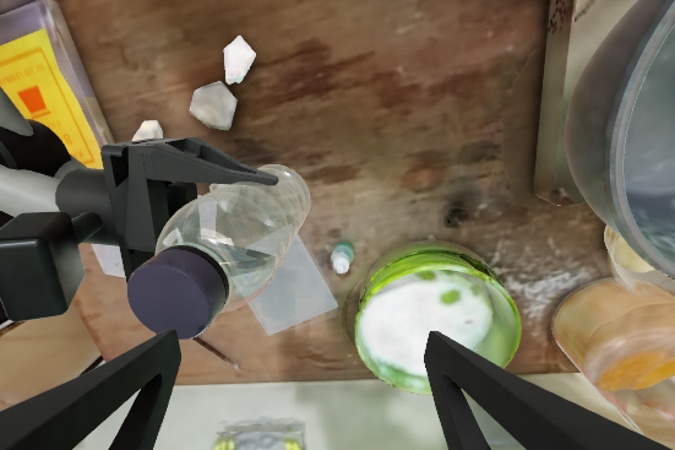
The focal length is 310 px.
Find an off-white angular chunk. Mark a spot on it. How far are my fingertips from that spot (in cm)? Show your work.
Where the fingertips would meet: at (304, 344), depth ≈ 11.3 cm
Off-white angular chunk: at (216, 113), depth ≈ 30.3 cm
Forward = object depth - fingertip depth = 30.3 - 11.3 = 19.0 cm
Right of the fingertips ≈ -9.4 cm
Down from the fingertips ≈ -16.5 cm
Straight-line distance = sqrt(forward^2 + right^2 + down^2) = sqrt(19.0^2 + (-9.4)^2 + (-16.5)^2) = 26.9 cm
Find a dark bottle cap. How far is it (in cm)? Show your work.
Pixel: (195, 285)
Opposite edges: (145, 262), (209, 326)
Apparent size = sqrt((209 - 145)^2 + (326 - 262)^2) = 91 px
True size ≈ 3.7 cm
Distance = focal length * true size / apparent size = 310 * 3.7 / 91 = 12.6 cm
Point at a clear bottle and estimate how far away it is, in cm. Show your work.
Pixel: (263, 222)
Opposite edges: (203, 195), (281, 262)
Apparent size = sqrt((281 - 203)^2 + (262 - 195)^2) = 103 px
True size ≈ 5.7 cm
Distance = focal length * true size / apparent size = 310 * 5.7 / 103 = 17.2 cm
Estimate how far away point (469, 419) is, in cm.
9.4
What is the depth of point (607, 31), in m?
0.222
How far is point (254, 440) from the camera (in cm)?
35.0
